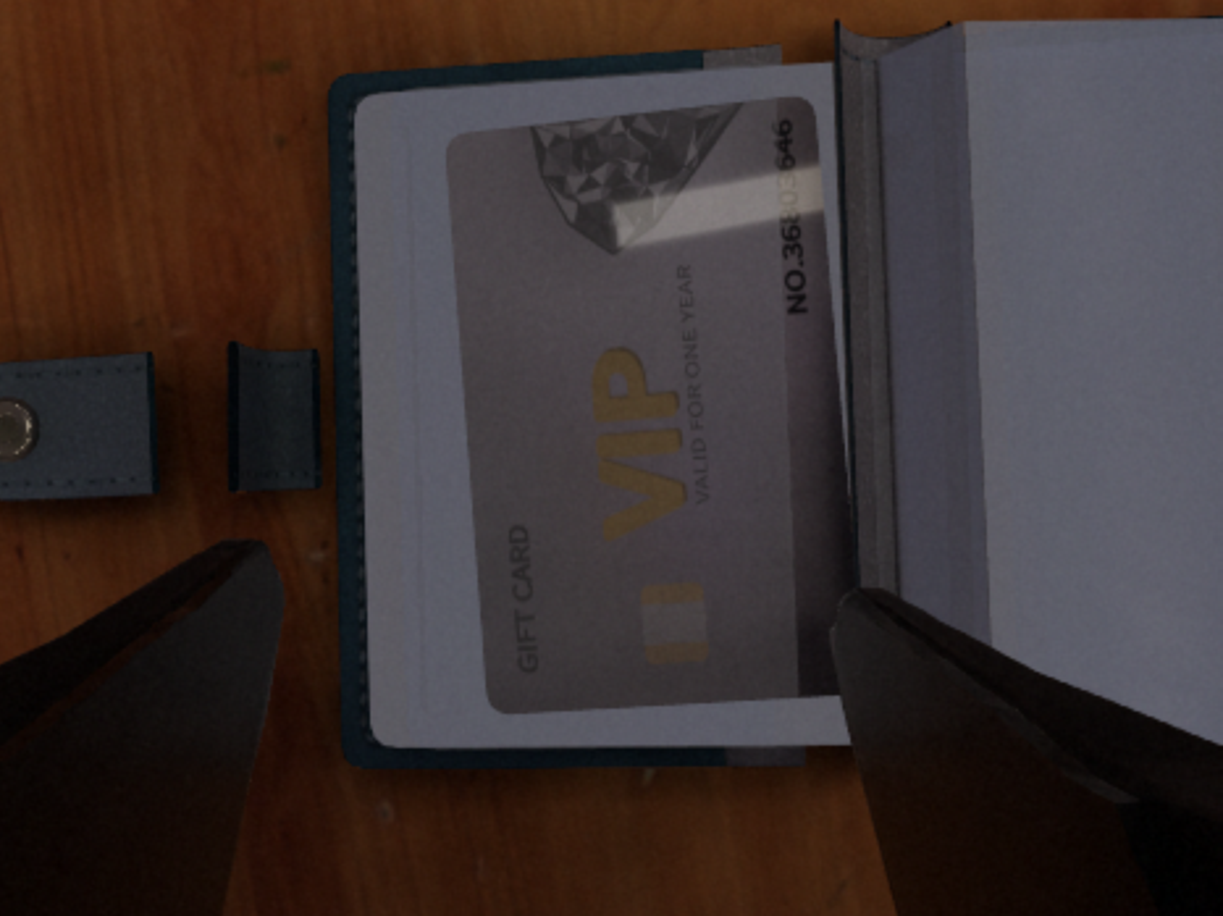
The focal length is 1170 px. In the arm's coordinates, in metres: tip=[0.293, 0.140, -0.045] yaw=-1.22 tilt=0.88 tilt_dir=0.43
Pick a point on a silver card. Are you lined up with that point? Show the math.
Silver card: at (801, 279)
Spot straight below the gripper: (567, 553)
Error right in the image ≈ 0.034 m
Error up in the image ≈ 0.039 m
Image right, in the arm's axes = (cos(yaw), sin(yaw)) = (cos(-1.22), sin(-1.22)) = (0.344, -0.939)
Image up, in the arm's axes = (-sin(yaw), cos(yaw)) = (0.939, 0.344)
Move = error right × image right + error up × image up = 0.034 × (0.344, -0.939) + 0.039 × (0.939, 0.344) = (0.048, -0.019) m
New position = tip + move = (0.293, 0.140) + (0.048, -0.019) = (0.341, 0.121) m
Length of the move = √(0.048² + (-0.019)²) = 0.052 m
Lined up (within 0.02 m)? 0.052 ≥ 0.02, so no
